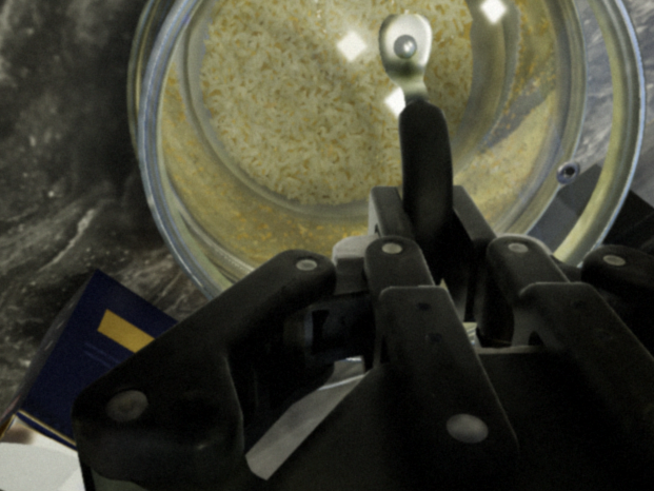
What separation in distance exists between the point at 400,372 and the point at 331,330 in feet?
0.124

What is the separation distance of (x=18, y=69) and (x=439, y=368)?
1.014ft

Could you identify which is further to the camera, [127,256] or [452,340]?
[127,256]

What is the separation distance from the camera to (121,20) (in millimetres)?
307

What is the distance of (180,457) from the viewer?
80mm

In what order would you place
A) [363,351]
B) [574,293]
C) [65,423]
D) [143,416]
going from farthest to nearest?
1. [65,423]
2. [363,351]
3. [574,293]
4. [143,416]

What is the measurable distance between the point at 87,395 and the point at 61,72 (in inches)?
10.93

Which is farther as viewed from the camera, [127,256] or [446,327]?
[127,256]

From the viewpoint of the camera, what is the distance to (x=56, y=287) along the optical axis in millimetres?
378

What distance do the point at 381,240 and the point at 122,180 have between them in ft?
0.837

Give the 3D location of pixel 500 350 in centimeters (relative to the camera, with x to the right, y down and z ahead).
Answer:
(2.9, 1.7, 10.2)

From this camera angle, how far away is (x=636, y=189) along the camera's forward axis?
1.337m

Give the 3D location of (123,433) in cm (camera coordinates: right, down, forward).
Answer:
(-2.6, 2.4, 8.0)

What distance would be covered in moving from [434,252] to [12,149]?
275 mm

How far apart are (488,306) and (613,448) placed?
0.185 ft

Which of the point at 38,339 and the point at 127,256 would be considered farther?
the point at 38,339

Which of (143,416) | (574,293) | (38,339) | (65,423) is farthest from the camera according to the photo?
(38,339)

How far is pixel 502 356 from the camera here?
100 mm

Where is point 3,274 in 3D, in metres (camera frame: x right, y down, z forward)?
(-0.196, 0.018, 0.372)

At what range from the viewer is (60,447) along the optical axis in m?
0.266

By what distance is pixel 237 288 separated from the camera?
0.112 meters

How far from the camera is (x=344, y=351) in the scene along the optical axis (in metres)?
0.127

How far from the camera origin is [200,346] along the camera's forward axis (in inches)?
3.76
